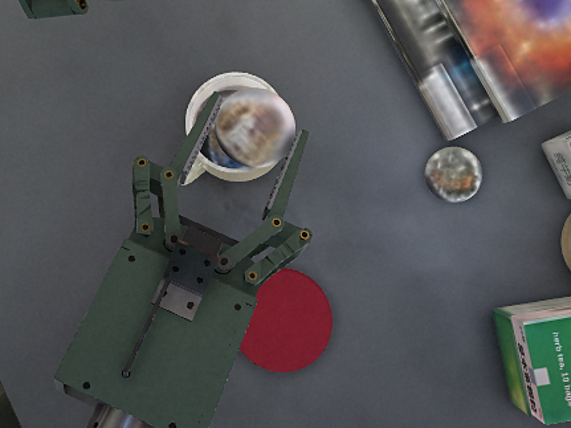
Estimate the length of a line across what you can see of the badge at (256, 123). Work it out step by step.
Actual span ≈ 5.9 cm
Edge pixels: (240, 164), (269, 91)
Span in the image = √((269 - 240)² + (164 - 91)²) = 79 px
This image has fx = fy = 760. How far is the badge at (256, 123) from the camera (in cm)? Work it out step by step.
Distance = focal length × actual span / span in the image = 760 × 5.9 / 79 = 56.8 cm
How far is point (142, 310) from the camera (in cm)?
45.6
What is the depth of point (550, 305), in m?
0.624
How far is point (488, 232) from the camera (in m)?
0.657
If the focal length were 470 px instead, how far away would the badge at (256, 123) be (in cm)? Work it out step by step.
Distance = focal length × actual span / span in the image = 470 × 5.9 / 79 = 35.1 cm
